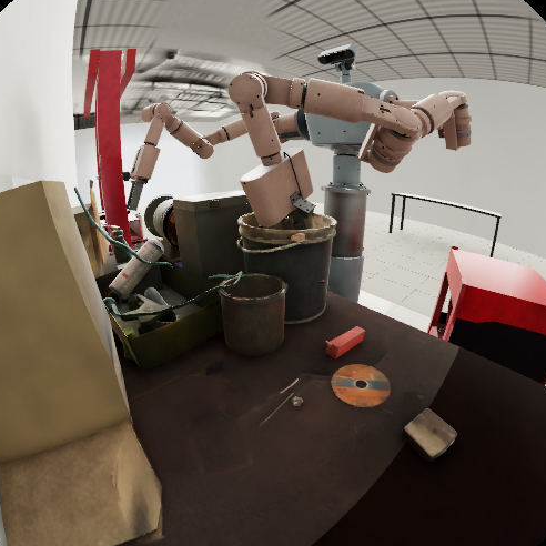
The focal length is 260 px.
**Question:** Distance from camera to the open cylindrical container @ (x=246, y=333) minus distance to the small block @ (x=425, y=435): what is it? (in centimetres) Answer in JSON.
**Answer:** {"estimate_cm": 16.3}

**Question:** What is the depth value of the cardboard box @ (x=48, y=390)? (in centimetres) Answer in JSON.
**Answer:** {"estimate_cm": 18.6}

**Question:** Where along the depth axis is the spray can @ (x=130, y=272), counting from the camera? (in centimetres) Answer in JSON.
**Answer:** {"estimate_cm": 55.9}

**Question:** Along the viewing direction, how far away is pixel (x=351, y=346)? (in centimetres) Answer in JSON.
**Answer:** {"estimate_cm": 42.7}

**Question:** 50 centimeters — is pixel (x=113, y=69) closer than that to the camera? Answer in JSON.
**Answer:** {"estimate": false}

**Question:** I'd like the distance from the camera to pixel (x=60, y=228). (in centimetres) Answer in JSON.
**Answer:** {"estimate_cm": 18.5}

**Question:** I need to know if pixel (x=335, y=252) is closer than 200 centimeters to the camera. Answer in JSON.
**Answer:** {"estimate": true}

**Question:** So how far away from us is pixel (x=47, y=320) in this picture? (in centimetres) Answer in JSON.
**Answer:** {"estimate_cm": 17.9}

